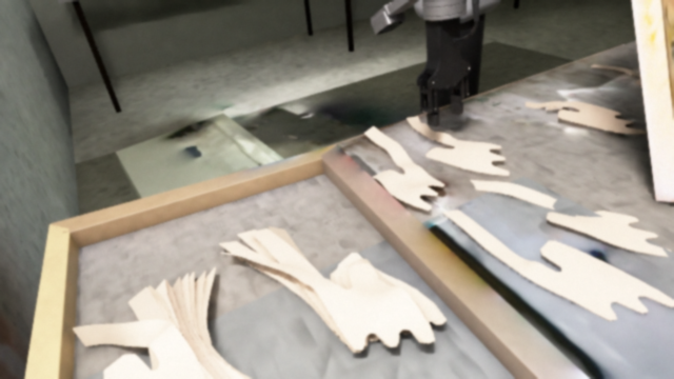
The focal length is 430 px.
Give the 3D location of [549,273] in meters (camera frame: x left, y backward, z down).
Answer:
(-0.214, -0.437, 0.084)

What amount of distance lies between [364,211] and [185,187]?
254 mm

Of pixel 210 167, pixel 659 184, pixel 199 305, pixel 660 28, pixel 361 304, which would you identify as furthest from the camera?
pixel 210 167

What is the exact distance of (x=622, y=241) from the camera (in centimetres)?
46.8

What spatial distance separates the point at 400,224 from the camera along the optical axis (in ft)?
1.613

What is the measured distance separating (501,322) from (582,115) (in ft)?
1.609

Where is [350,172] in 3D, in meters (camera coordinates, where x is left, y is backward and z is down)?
(-0.018, -0.598, -0.024)

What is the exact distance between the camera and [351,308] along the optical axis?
0.399m

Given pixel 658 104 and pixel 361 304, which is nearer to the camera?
pixel 361 304

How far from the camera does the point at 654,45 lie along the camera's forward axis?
1.559 feet

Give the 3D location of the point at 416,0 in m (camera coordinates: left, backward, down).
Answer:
(-0.115, -0.629, -0.274)

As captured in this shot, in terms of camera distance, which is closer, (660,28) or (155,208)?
(660,28)

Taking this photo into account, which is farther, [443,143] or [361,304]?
[443,143]

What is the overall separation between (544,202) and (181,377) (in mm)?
451

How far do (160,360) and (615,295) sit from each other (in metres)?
0.412

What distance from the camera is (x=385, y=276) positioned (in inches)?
17.59

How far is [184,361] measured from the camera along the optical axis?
34.7cm

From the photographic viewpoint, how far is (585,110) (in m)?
0.719

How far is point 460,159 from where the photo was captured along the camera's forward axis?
64.0cm

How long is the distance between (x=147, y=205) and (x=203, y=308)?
21.7 centimetres

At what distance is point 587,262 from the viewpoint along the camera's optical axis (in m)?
0.442

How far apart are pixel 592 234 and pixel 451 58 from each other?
296mm

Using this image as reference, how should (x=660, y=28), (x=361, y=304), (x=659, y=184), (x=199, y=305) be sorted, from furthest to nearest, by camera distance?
(x=659, y=184), (x=660, y=28), (x=199, y=305), (x=361, y=304)
